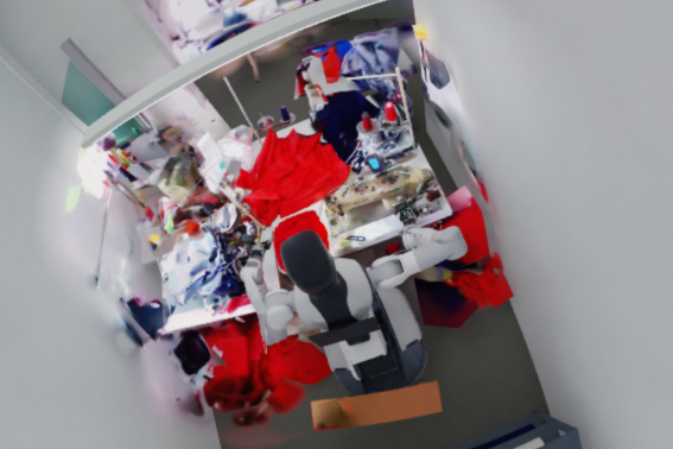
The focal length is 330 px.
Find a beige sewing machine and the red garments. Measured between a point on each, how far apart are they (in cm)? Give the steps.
Beige sewing machine: pixel (363, 197), depth ≈ 165.2 cm
Red garments: pixel (266, 162), depth ≈ 194.7 cm
Gap in the image plane ≈ 59.9 cm
Depth gap = 194.7 − 165.2 = 29.5 cm
Total distance = √(gap in the image plane² + depth gap²) = √(59.9² + 29.5²) = 66.8 cm
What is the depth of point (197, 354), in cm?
204.4
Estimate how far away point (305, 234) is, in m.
1.07
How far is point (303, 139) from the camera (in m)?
2.00
